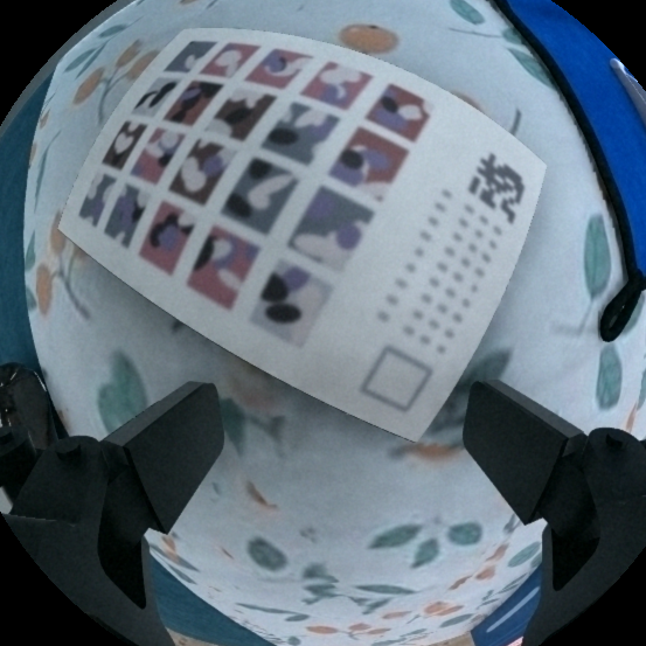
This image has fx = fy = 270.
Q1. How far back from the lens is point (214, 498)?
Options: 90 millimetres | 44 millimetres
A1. 90 millimetres

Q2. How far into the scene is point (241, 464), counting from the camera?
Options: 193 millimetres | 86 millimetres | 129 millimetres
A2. 86 millimetres

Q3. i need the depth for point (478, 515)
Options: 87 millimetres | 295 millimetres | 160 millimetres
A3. 87 millimetres

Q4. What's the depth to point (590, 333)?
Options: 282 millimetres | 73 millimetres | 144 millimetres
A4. 73 millimetres

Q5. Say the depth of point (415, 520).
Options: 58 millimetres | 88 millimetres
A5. 88 millimetres

